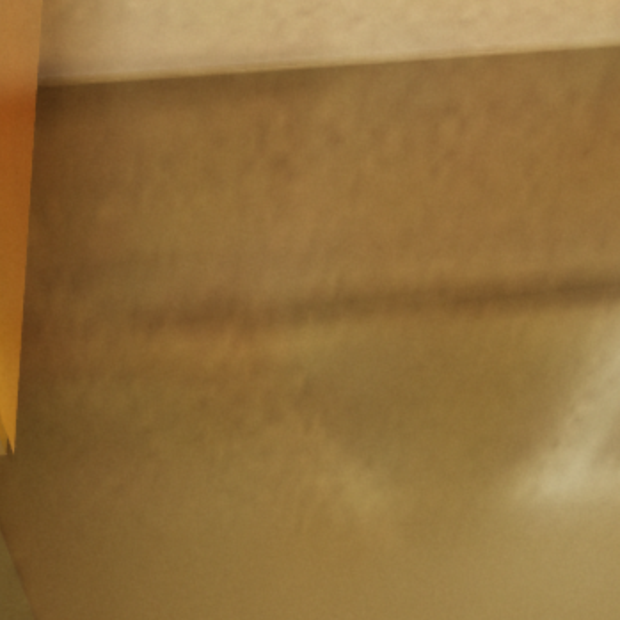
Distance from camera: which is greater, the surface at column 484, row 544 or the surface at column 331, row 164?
surface at column 484, row 544
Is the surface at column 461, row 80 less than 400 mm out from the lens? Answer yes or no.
Yes
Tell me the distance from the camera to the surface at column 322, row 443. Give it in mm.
285
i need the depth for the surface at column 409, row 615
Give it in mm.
310
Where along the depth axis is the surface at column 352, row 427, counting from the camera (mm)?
283
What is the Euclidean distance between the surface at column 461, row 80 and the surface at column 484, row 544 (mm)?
68
